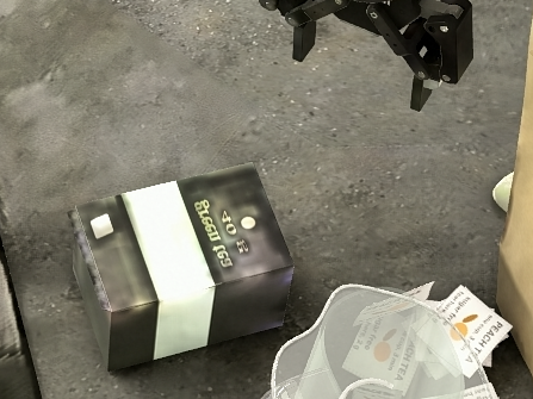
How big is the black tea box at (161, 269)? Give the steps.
Actual span ≈ 15.1 cm
Opposite edges: (80, 291), (283, 237)
Span in pixels = sqrt((283 - 80)^2 + (291 - 237)^2) = 210 px
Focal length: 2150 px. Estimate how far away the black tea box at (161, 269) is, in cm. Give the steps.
Distance = focal length * actual span / span in pixels = 2150 * 15.1 / 210 = 154.6 cm
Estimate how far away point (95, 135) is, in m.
1.60
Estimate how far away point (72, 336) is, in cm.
150.4
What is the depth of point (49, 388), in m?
1.48
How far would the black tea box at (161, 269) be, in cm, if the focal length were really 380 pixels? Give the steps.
Distance = focal length * actual span / span in pixels = 380 * 15.1 / 210 = 27.3 cm
